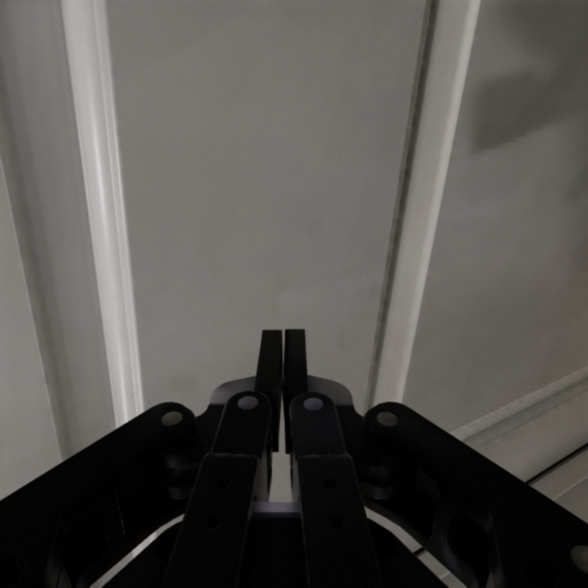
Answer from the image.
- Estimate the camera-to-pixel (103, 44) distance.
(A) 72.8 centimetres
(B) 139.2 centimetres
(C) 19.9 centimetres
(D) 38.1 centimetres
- C
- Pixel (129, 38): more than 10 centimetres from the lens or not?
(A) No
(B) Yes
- B
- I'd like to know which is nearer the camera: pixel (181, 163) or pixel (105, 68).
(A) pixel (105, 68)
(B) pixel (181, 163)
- A
